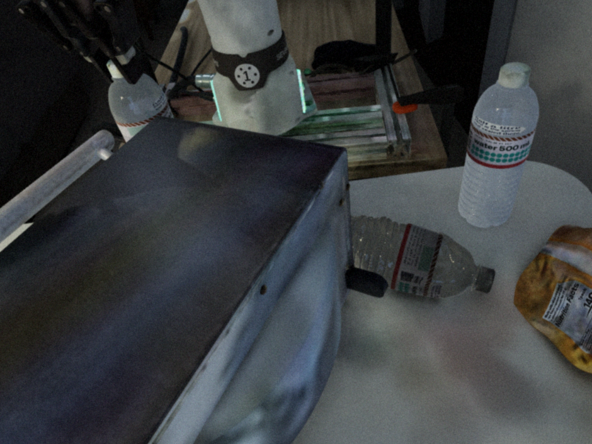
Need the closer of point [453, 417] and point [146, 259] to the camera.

Point [146, 259]

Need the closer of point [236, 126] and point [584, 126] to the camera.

Point [236, 126]

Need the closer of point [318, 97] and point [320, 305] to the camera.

Point [320, 305]

